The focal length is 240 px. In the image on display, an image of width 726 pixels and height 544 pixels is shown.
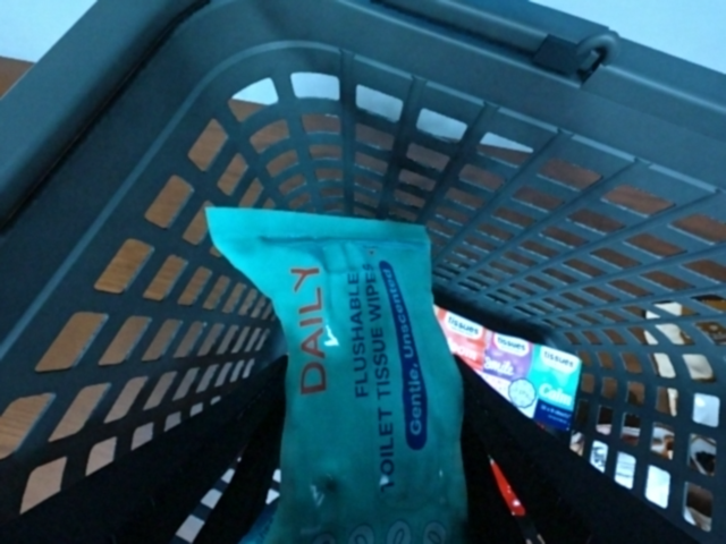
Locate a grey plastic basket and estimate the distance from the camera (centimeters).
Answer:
(127, 118), 9.1 centimeters

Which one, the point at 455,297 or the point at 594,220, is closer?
the point at 455,297

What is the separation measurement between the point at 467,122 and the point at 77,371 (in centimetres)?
21.6

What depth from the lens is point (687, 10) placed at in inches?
9.08

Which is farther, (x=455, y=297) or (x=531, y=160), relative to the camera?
(x=455, y=297)

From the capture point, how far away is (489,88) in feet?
0.359

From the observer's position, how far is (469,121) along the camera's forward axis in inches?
4.89

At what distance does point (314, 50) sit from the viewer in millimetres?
120

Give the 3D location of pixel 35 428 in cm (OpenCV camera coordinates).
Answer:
(-13.4, 6.4, 9.9)

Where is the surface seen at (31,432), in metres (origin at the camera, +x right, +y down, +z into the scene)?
(-0.134, 0.065, 0.098)

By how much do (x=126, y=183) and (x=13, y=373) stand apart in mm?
79

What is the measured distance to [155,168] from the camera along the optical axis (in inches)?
4.14

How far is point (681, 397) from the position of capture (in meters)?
0.205

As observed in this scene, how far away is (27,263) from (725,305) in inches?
25.97

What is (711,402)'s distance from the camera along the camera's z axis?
0.313m

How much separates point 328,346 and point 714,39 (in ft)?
1.578

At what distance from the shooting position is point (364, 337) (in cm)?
6.4

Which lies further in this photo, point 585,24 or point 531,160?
point 531,160
